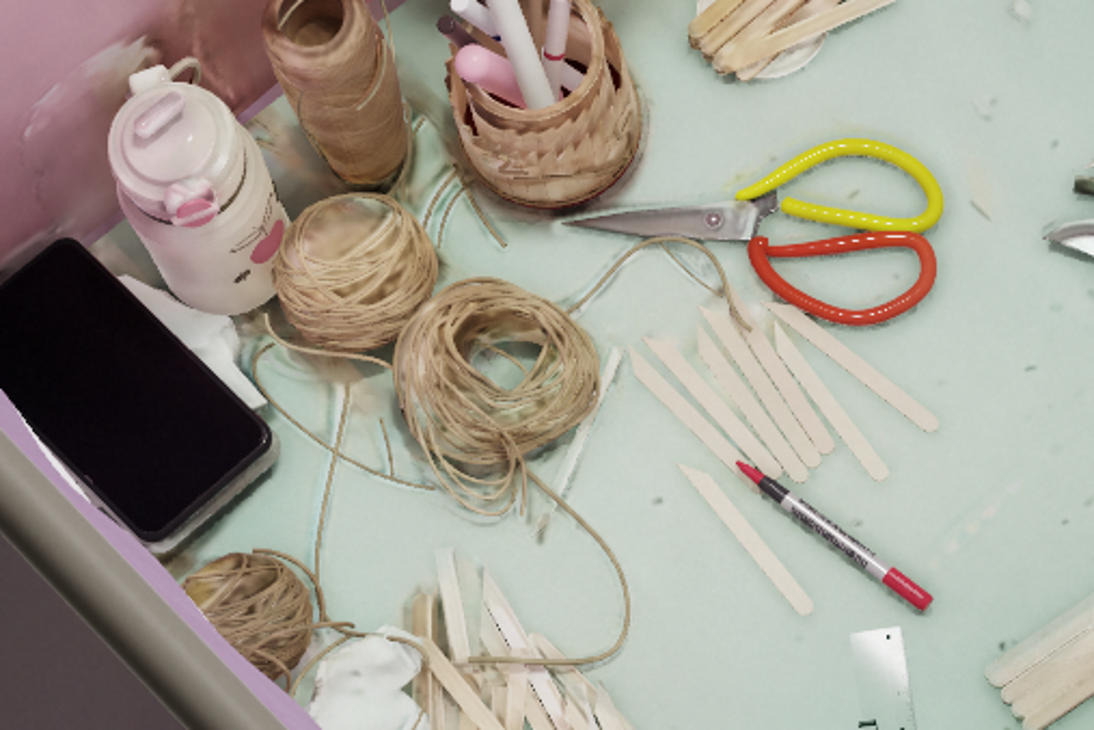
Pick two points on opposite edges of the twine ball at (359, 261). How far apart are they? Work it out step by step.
Actual size ≈ 8.3 cm
Edges: (301, 332), (403, 209)
Apparent size = √((403 - 301)² + (332 - 209)²) = 160 px
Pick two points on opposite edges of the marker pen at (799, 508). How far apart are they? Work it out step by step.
Actual size ≈ 10.0 cm
Edges: (735, 460), (886, 573)
Apparent size = √((886 - 735)² + (573 - 460)²) = 189 px
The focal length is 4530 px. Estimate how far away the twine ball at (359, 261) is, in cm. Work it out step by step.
Distance from the camera = focal length · actual size / apparent size = 4530 · 8.3 / 160 = 235.0 cm
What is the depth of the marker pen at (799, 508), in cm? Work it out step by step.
Distance from the camera = focal length · actual size / apparent size = 4530 · 10.0 / 189 = 239.7 cm
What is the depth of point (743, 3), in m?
2.421
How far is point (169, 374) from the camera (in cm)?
236.7
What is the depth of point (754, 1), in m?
2.421
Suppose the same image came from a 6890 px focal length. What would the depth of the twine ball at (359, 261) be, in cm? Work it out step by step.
Distance from the camera = focal length · actual size / apparent size = 6890 · 8.3 / 160 = 357.4 cm
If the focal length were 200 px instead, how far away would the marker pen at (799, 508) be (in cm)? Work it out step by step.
Distance from the camera = focal length · actual size / apparent size = 200 · 10.0 / 189 = 10.6 cm
